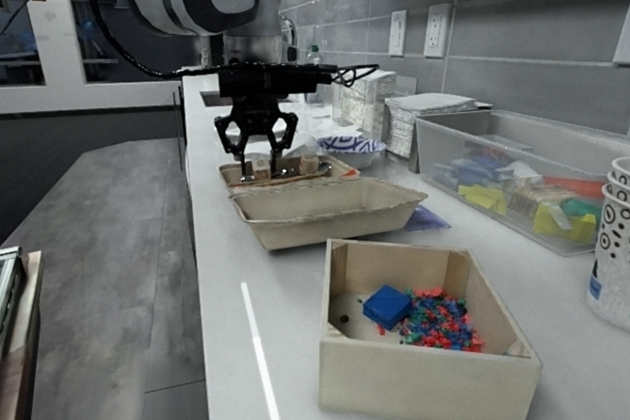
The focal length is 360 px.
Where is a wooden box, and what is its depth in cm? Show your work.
Pixel: (346, 358)
Opposite edges: (320, 328), (532, 345)
Apparent size = √((532 − 320)² + (345 − 328)²) = 213 px
Real size ≈ 13.2 cm
Distance from the camera = focal length × real size ÷ apparent size = 360 × 13.2 ÷ 213 = 22.3 cm
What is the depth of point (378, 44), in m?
1.125
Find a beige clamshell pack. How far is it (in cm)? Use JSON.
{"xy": [355, 202], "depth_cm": 56.2}
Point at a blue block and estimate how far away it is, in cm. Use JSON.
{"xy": [384, 300], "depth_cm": 33.0}
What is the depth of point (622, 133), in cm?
51.3
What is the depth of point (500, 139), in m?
0.653
